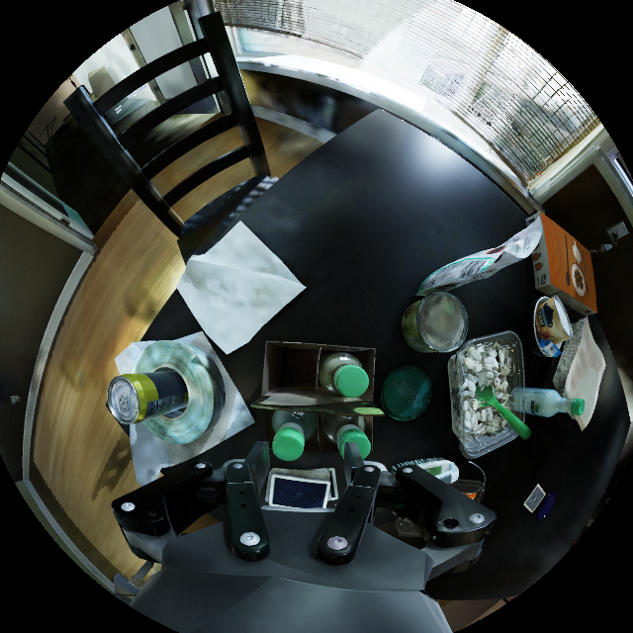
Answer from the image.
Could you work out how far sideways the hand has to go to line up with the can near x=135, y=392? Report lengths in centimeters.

Left: 18.1 cm.

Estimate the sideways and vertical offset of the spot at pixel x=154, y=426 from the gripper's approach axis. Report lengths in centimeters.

Left: 23.6 cm; down: 5.5 cm.

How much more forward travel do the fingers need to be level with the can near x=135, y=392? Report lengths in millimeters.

41 mm.

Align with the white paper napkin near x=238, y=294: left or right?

Left.

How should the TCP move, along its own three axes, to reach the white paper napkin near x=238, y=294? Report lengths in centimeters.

Left: 11.2 cm; up: 15.2 cm; forward: 18.8 cm.

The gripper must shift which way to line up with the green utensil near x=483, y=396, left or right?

Right.

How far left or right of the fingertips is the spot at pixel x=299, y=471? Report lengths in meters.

Left: 0.019 m.

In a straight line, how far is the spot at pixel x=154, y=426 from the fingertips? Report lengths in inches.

10.9 in.

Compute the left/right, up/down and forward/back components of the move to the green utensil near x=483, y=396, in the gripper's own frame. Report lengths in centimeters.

Right: 27.5 cm; down: 1.5 cm; forward: 16.2 cm.

